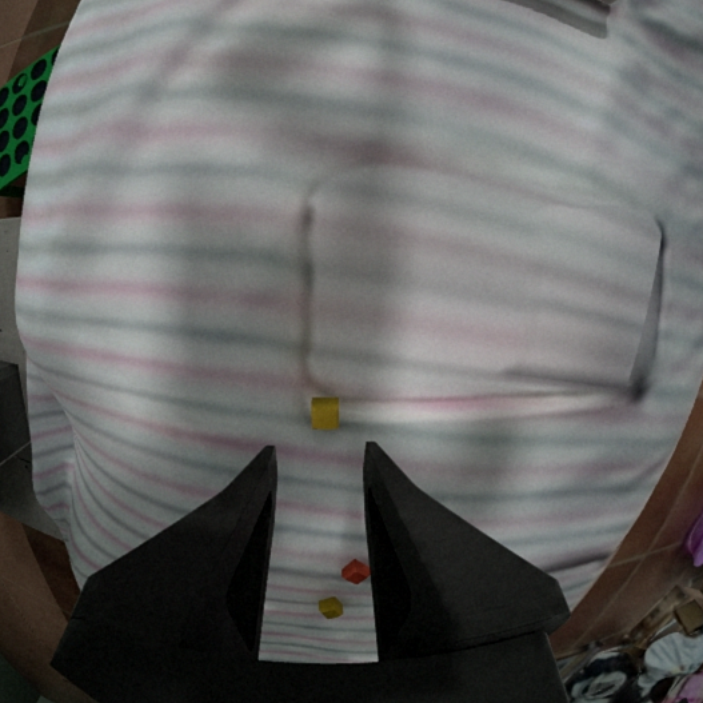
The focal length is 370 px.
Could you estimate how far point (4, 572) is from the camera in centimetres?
77.4

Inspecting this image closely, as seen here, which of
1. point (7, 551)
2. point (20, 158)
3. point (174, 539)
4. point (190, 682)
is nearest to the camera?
point (190, 682)

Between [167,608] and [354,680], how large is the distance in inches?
1.05

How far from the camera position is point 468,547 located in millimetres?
54

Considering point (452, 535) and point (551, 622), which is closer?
point (551, 622)

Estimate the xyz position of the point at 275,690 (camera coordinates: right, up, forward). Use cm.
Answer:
(-0.8, -4.2, 3.1)

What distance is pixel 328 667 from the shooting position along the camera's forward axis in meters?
0.034

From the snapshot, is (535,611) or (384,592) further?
(384,592)

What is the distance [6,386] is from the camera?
0.311 meters

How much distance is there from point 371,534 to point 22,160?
0.691 m

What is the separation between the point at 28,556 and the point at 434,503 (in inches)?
56.09

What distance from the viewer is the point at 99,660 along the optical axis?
0.091 feet

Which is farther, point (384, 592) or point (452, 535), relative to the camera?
point (384, 592)

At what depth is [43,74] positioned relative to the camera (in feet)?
1.036

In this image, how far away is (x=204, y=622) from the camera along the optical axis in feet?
0.140

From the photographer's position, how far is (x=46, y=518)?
0.398m

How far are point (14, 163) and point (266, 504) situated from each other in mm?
674

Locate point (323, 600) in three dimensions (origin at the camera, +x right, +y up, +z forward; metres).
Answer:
(-0.013, -0.135, 0.166)

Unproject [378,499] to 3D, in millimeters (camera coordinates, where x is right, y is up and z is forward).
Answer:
(7, -37, 86)

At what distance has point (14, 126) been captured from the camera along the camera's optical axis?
33.5 cm

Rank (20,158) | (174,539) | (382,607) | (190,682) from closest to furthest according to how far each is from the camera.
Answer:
(190,682) < (174,539) < (382,607) < (20,158)

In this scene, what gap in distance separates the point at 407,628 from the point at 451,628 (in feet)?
0.079

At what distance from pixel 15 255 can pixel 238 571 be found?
0.460 m
